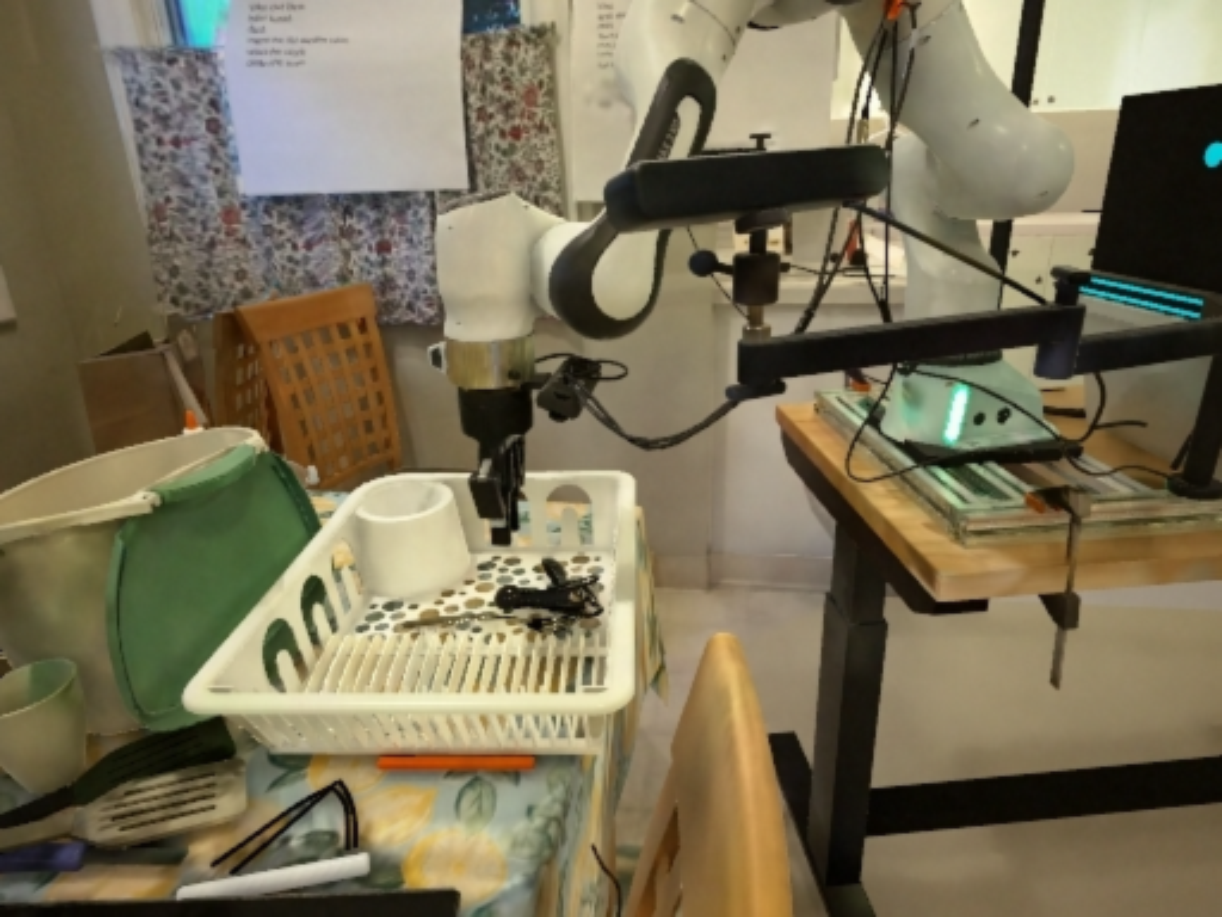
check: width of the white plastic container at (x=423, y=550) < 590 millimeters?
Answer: Yes
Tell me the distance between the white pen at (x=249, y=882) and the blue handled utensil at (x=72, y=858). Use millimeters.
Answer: 143 millimeters
